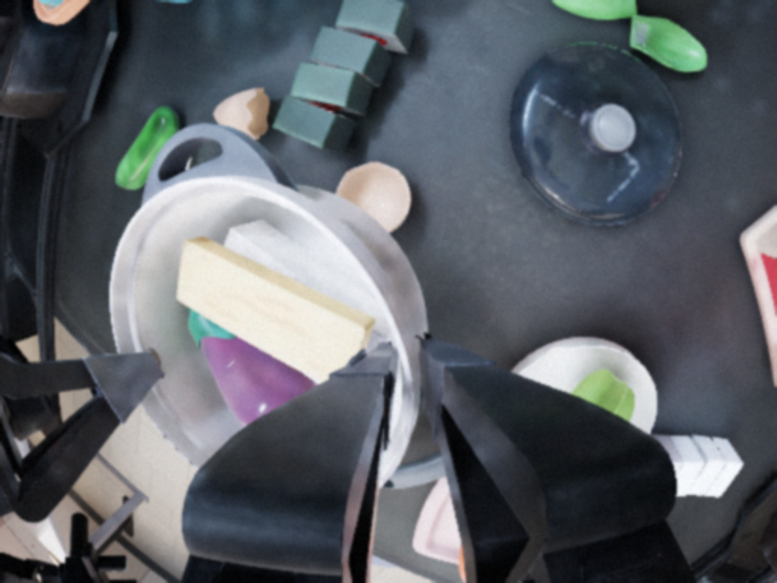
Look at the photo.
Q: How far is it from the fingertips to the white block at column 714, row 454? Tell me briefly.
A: Around 11.3 in to the white block at column 714, row 454.
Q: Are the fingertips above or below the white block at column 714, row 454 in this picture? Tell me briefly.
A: In the picture, the fingertips are above the white block at column 714, row 454.
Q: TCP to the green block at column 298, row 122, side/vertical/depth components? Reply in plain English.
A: 2.2 in to the left, 2.4 in up and 5.2 in forward, gripper frame.
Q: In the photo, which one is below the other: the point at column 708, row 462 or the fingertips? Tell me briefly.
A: The point at column 708, row 462 appears below the fingertips in the photo.
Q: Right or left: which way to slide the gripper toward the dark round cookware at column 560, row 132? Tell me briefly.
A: Should be right.
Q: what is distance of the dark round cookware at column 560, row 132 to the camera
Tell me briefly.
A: Estimated at 7.6 in.
